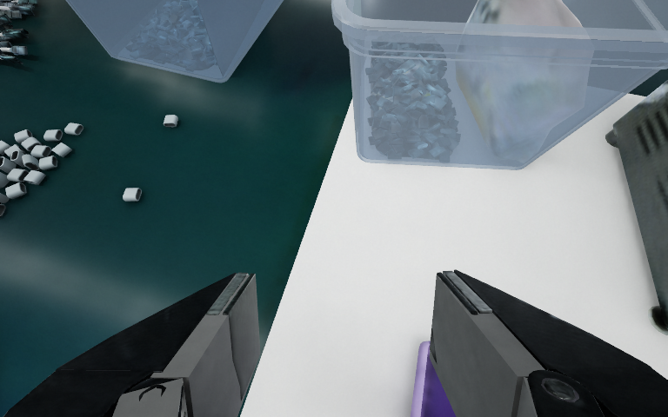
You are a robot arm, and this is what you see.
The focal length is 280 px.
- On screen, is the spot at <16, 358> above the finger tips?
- No
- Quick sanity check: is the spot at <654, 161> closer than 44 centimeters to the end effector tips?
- Yes
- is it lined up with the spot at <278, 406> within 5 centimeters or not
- No
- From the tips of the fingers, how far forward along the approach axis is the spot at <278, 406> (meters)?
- 0.055 meters
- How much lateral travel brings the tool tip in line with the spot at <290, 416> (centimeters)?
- 2.7 centimeters left
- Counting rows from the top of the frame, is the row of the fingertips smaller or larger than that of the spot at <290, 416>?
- Smaller
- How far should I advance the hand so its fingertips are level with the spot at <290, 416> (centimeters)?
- 5.2 centimeters
